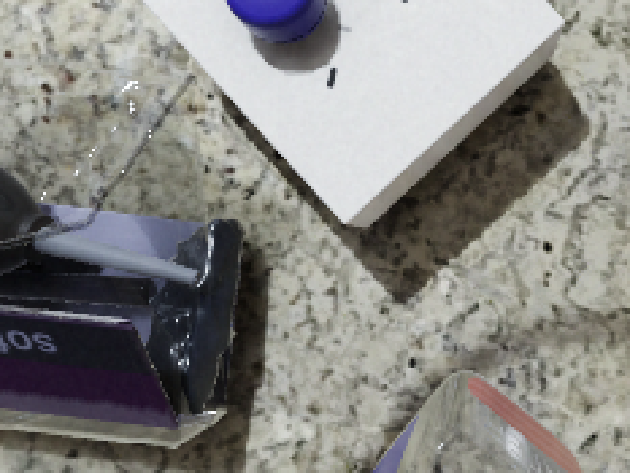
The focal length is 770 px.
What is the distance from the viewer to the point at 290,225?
1.024 feet

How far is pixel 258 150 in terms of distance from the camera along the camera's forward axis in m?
0.316

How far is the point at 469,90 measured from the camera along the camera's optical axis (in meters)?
0.253

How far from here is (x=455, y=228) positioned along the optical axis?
11.74 inches

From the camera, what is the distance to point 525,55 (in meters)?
0.249

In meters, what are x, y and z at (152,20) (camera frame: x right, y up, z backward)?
(-0.060, 0.085, -0.326)

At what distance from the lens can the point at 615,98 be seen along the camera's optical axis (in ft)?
0.939

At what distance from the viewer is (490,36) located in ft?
0.826

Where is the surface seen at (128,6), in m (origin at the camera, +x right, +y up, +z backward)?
(-0.070, 0.090, -0.328)

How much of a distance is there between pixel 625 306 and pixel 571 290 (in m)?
0.022

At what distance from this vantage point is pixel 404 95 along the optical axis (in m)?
0.257

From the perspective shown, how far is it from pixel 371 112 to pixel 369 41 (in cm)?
2.3

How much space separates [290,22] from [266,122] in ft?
0.114
